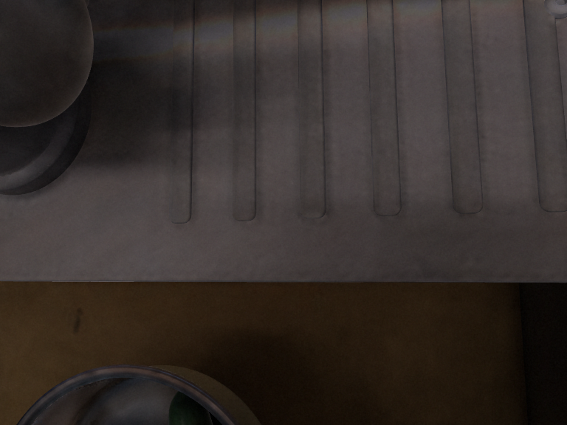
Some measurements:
Estimate depth: the spot at pixel (250,12).
Answer:
12.1 centimeters
Work out how far the spot at pixel (486,269) is from the camera's viewpoint.
Answer:
10.1 centimeters
Depth of the spot at pixel (257,38) from the viewer?
Answer:
12.0 centimeters
Give the depth of the spot at pixel (39,155) relative to the camera.
Answer:
12.4 centimeters
Estimate the distance between the camera and the spot at pixel (425,344).
Answer:
18.7 centimeters
So how far is the spot at pixel (486,269) from the spot at pixel (334,346)?
Answer:
11.0 centimeters
Estimate depth: the spot at pixel (115,341).
Answer:
22.7 centimeters
For this image, determine the depth of the spot at pixel (334,346).
Answer:
19.8 centimeters
